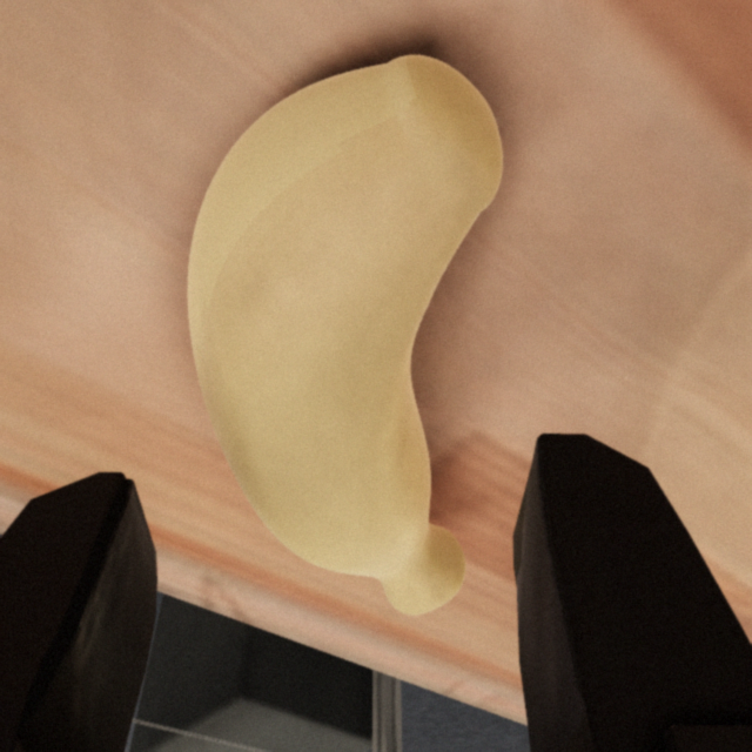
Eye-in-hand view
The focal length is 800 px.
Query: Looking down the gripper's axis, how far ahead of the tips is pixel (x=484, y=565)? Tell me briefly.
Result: Approx. 30mm.
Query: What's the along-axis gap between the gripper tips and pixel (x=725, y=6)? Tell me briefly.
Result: Still 29mm.
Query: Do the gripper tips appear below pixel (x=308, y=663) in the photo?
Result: No.
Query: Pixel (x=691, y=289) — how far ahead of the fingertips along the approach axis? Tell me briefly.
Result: Roughly 29mm ahead of the tips.
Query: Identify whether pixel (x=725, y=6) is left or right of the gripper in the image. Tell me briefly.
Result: Looks like right.
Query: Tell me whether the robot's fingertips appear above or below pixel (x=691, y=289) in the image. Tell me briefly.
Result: The robot's fingertips appear below pixel (x=691, y=289) in the image.
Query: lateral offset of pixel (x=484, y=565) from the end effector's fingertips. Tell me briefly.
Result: Approximately 28mm to the right.
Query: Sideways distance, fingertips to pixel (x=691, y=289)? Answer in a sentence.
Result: It comes to 51mm to the right.
